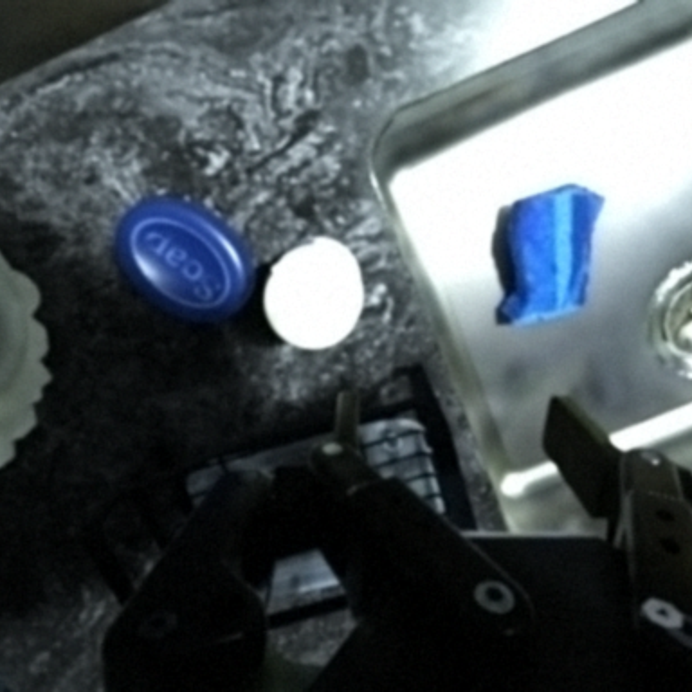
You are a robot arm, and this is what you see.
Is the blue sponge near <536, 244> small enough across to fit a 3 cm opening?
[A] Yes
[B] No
[B] No
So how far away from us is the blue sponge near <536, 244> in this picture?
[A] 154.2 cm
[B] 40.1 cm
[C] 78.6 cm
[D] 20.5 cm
[B] 40.1 cm
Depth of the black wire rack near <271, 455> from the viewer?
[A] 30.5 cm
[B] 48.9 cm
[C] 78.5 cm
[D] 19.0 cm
[A] 30.5 cm
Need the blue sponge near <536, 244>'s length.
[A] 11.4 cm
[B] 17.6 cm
[A] 11.4 cm
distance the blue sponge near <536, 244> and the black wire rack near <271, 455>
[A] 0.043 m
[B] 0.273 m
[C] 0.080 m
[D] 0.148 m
[B] 0.273 m
